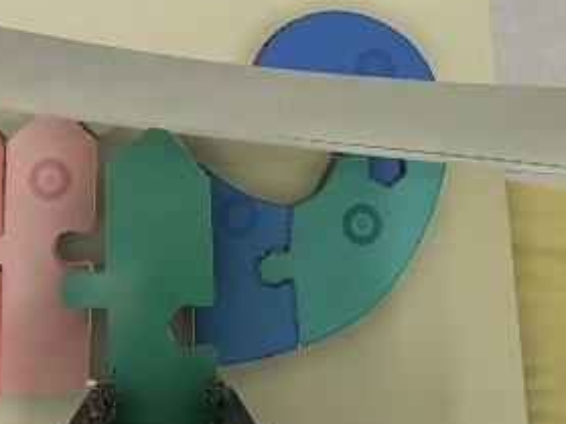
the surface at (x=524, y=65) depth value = 1016 mm
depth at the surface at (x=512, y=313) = 156 mm
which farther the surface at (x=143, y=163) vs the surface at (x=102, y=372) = the surface at (x=102, y=372)
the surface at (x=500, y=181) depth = 152 mm
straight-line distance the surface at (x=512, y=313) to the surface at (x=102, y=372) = 107 mm
